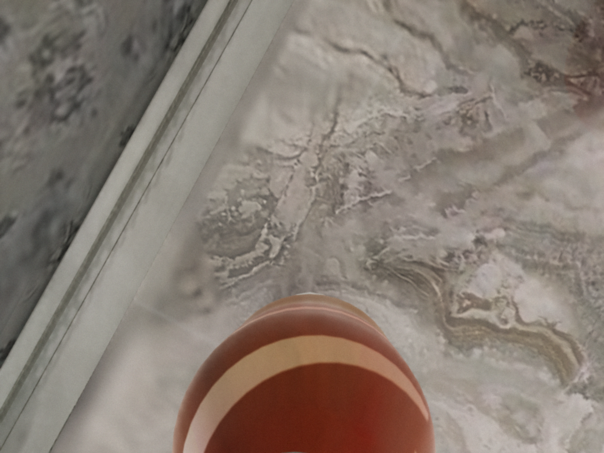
The distance from the camera to point 310,155 is 26.7 centimetres.
Point 190,345 lies at roughly 26.3 centimetres from the camera.
Between point 234,148 and point 178,102, the greater distance from the camera belongs to point 178,102.
Taking depth into account, point 178,102 and point 171,388 are 14.1 centimetres apart.
In the real scene, point 419,144 and point 361,14 are separated by 5.8 centimetres, point to point.
In camera coordinates, point 419,144 has a depth of 26.5 centimetres.
Looking through the camera, point 361,14 is about 27.1 centimetres away.
